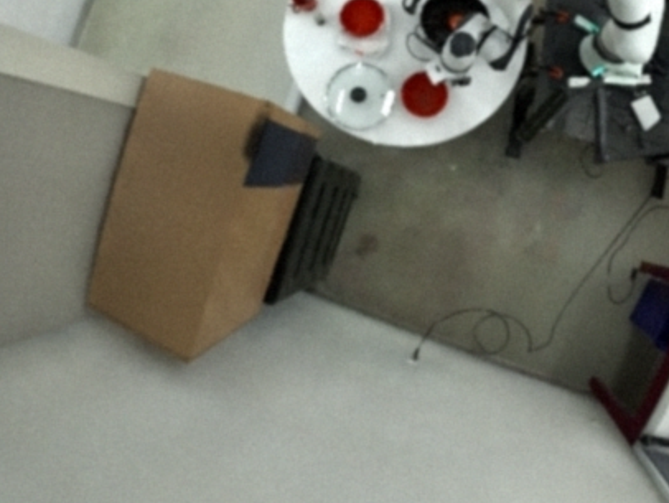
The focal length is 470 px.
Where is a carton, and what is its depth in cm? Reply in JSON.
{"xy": [162, 264], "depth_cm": 108.3}
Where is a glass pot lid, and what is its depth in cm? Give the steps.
Location: (355, 103)
Edge pixels: (325, 96), (393, 96)
Size in pixels = 393 - 325 = 68 px
True size: about 24.6 cm
Distance = focal length * true size / size in pixels = 470 * 24.6 / 68 = 170.0 cm
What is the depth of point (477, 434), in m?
1.346
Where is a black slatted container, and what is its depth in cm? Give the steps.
Location: (307, 251)
Edge pixels: (293, 295), (339, 165)
Size in pixels = sqrt((339 - 293)^2 + (295 - 165)^2) = 138 px
True size: about 51.7 cm
Distance = focal length * true size / size in pixels = 470 * 51.7 / 138 = 176.1 cm
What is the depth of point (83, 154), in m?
1.032
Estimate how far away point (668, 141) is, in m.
1.220
